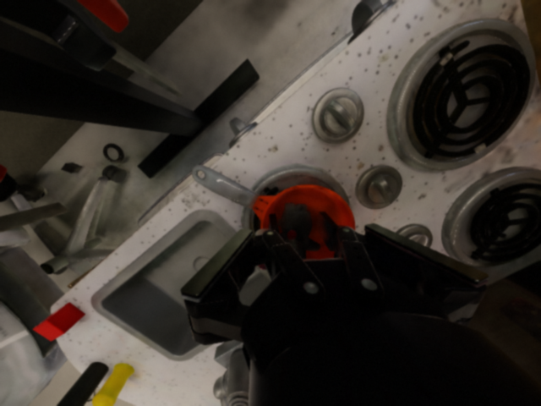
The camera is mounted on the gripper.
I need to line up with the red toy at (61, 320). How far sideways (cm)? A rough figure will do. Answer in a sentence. In the left-right direction, the red toy at (61, 320) is displaced from the claw by 32 centimeters left.
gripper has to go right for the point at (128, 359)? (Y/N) N.
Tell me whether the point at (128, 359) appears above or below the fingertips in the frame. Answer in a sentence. In the frame, the point at (128, 359) is below the fingertips.
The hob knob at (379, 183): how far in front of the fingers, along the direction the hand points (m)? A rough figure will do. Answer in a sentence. To be level with the hob knob at (379, 183), the gripper must still advance 0.02 meters.
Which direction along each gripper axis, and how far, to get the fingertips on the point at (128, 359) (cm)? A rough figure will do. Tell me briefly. It's 27 centimeters left, 28 centimeters down and 4 centimeters forward.
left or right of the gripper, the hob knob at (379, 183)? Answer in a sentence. In the photo, the hob knob at (379, 183) is found to the right of the gripper.
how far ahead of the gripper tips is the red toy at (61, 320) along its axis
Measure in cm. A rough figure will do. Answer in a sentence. The red toy at (61, 320) lies ahead of the gripper tips, along the gripper axis, by 2 centimeters.
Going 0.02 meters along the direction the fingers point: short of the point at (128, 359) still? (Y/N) Y.
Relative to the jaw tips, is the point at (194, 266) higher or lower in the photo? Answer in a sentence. In the photo, the point at (194, 266) appears lower than the jaw tips.
